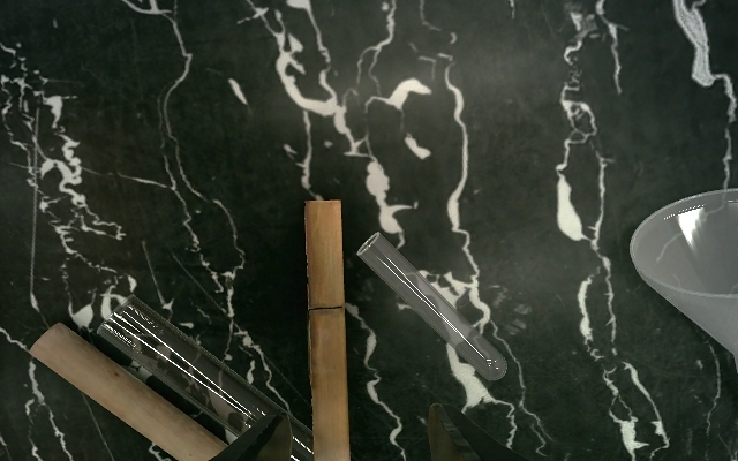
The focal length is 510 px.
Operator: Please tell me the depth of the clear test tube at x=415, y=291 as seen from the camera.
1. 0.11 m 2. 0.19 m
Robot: 2.
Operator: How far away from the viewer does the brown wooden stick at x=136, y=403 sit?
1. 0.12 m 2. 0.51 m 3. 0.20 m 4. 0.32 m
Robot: 3.
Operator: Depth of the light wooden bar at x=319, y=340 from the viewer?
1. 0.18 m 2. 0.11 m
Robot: 1.
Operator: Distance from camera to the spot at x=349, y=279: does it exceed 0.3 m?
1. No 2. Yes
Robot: 1.
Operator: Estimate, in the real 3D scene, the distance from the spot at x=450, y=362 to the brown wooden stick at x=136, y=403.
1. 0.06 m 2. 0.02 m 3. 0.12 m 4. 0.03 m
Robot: 3.
